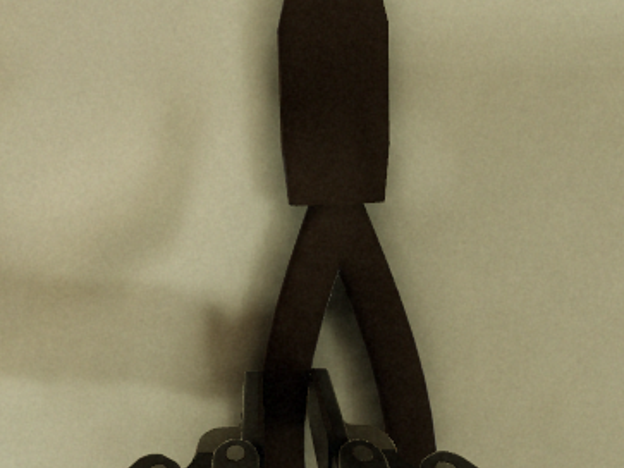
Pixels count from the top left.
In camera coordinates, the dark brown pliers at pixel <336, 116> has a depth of 4.6 inches.
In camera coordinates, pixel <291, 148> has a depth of 4.7 inches.
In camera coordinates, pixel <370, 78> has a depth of 4.6 inches.
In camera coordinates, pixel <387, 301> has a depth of 5.2 inches.
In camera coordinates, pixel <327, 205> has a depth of 4.9 inches.
